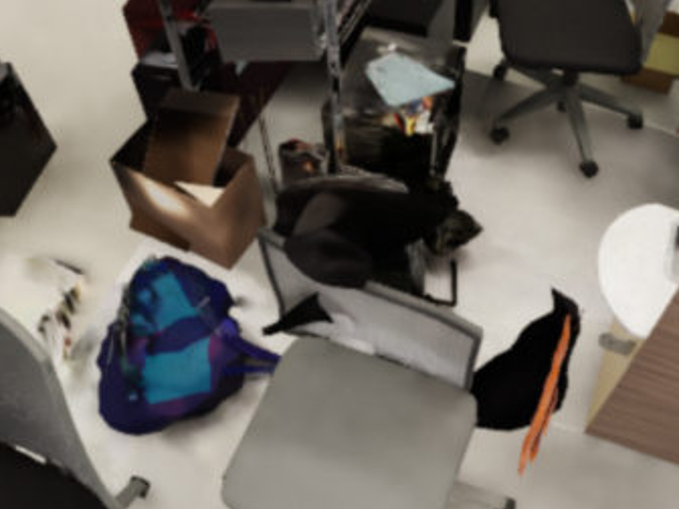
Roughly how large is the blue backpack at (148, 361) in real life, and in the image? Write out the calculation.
Actual size ≈ 50.5 cm
Endpoints: (99, 400), (232, 297)
Size in the image = √((232 − 99)² + (400 − 297)²) = 168 px
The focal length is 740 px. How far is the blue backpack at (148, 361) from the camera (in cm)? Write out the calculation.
Depth = focal length × actual size / size in the image = 740 × 50.5 / 168 = 222.4 cm
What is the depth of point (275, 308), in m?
2.27
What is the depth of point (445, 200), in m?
1.49
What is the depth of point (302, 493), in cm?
150.0
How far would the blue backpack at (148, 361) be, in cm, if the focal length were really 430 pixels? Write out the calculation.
Depth = focal length × actual size / size in the image = 430 × 50.5 / 168 = 129.3 cm
